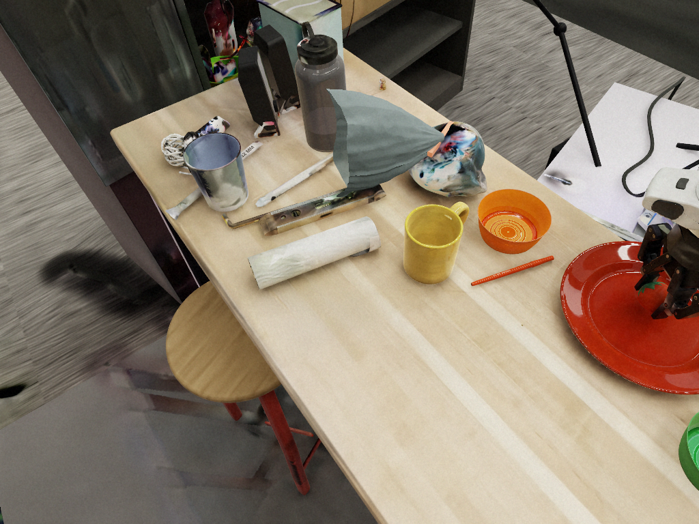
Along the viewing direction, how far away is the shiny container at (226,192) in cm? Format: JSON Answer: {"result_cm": 84.8}
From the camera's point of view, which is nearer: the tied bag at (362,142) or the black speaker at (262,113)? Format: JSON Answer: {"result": "tied bag"}
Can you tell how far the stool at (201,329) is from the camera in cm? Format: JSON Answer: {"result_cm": 110.7}
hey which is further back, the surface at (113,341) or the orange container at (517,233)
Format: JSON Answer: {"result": "surface at (113,341)"}
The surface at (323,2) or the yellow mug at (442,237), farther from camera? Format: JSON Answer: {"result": "surface at (323,2)"}
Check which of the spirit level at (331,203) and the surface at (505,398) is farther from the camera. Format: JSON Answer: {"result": "spirit level at (331,203)"}
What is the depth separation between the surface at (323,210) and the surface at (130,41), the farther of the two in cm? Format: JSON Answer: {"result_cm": 33.0}
